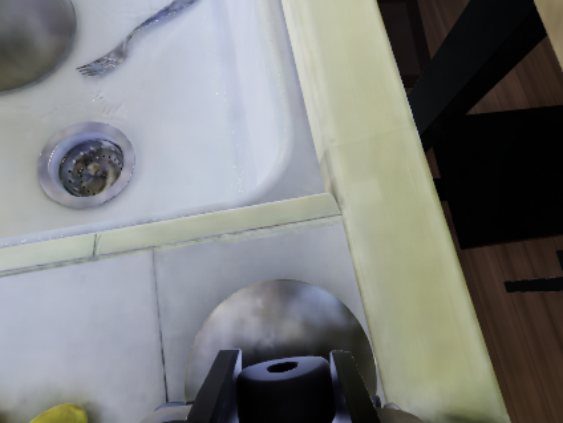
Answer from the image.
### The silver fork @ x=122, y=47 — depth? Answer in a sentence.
The camera's distance to the silver fork @ x=122, y=47 comes out to 41.2 cm.

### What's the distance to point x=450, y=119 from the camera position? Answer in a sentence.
In camera coordinates, point x=450, y=119 has a depth of 49.0 cm.

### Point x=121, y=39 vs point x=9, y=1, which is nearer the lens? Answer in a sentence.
The nearer to the camera, of point x=121, y=39 and point x=9, y=1, is point x=9, y=1.

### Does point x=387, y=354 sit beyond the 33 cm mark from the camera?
No.

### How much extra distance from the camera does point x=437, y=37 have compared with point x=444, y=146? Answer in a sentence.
Along the depth axis, point x=437, y=37 lies beyond point x=444, y=146 by 38.1 cm.

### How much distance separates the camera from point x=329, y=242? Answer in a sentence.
Relative to the camera, point x=329, y=242 sits at a depth of 16.9 cm.

